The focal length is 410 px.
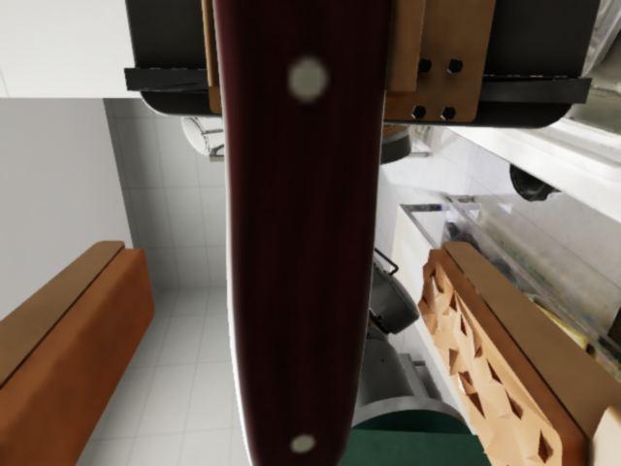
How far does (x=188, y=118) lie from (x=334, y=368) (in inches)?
20.55

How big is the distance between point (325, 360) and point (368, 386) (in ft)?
1.330

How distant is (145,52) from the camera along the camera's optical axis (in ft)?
0.436

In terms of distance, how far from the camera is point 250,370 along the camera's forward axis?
75 millimetres

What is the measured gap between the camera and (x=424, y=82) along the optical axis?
112mm

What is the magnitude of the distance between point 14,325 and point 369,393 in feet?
1.451

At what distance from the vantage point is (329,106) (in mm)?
57

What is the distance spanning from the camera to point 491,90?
0.119 metres

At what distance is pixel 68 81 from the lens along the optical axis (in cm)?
117.4

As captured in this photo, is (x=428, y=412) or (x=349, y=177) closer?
(x=349, y=177)

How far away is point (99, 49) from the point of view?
3.762 feet

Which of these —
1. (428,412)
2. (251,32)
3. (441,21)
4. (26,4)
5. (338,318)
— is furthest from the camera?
(26,4)

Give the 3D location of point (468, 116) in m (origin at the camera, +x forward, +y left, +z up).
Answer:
(0.113, -0.044, 0.033)

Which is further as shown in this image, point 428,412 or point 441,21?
point 428,412

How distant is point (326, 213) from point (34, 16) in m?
1.399

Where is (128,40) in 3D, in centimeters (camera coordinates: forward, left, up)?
(114.5, 51.4, 54.4)

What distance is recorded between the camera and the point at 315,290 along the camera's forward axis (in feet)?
0.228
